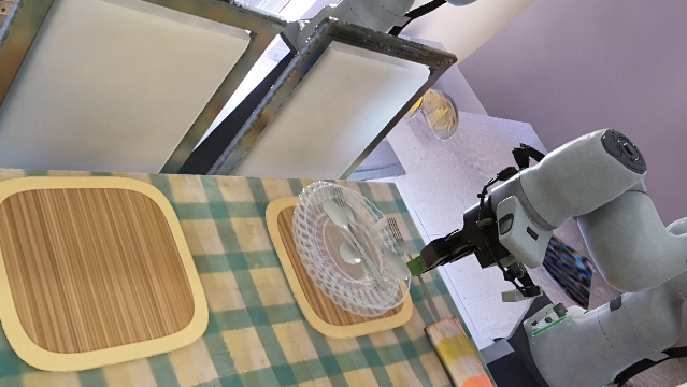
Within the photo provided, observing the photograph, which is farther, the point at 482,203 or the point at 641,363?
the point at 641,363

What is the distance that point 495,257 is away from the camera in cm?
95.7

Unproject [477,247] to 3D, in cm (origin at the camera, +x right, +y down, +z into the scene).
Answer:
(19.3, 7.8, 104.0)

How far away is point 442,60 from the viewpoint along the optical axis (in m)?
1.196

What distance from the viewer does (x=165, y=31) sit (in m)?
0.798

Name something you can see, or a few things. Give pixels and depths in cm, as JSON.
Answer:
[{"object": "dark framed whitish panel", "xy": [323, 139], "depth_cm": 119.7}, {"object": "silver spoon", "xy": [394, 266], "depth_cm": 114.0}]

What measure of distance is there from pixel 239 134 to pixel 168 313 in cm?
33.4

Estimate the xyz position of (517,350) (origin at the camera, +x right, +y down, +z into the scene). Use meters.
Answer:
(0.325, 0.296, 1.373)

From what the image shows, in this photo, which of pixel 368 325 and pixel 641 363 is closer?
pixel 368 325

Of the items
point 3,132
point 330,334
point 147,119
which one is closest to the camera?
point 3,132

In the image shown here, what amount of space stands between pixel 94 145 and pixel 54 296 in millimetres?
217

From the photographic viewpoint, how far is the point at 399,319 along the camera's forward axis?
1192 mm

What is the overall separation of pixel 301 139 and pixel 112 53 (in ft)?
1.420

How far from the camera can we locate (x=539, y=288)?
983 millimetres

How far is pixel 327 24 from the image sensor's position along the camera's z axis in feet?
3.197

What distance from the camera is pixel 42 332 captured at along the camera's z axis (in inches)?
29.22

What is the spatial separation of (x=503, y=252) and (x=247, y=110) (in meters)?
0.801

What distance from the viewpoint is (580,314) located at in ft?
4.552
